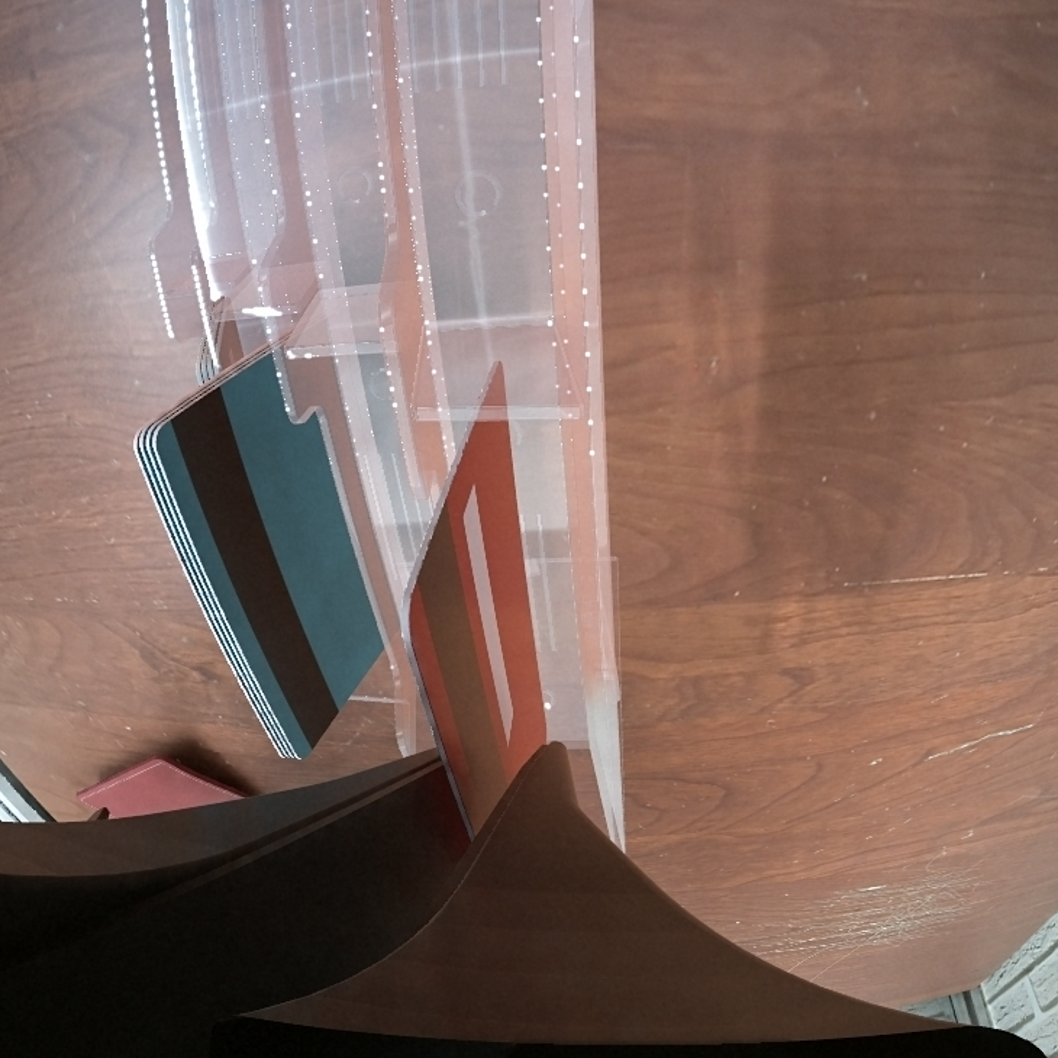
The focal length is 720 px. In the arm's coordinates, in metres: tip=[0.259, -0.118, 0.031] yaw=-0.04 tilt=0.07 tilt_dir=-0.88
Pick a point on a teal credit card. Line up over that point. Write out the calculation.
Teal credit card: pixel (142, 447)
Spot straight below the gripper: (532, 595)
Gap right in the picture ≈ -0.063 m
Gap up in the picture ≈ 0.037 m
Picture right, in the arm's axes = (cos(yaw), sin(yaw)) = (cos(-0.04), sin(-0.04)) = (0.999, -0.040)
Picture up, in the arm's axes = (-sin(yaw), cos(yaw)) = (0.040, 0.999)
Move = gap right × picture right + gap up × picture up = -0.063 × (0.999, -0.040) + 0.037 × (0.040, 0.999) = (-0.061, 0.039) m
New position = tip + move = (0.259, -0.118) + (-0.061, 0.039) = (0.198, -0.079) m
Distance to move = √((-0.061)² + 0.039²) = 0.072 m
Lined up to begin with (within 0.02 m)? 0.072 ≥ 0.02, so no
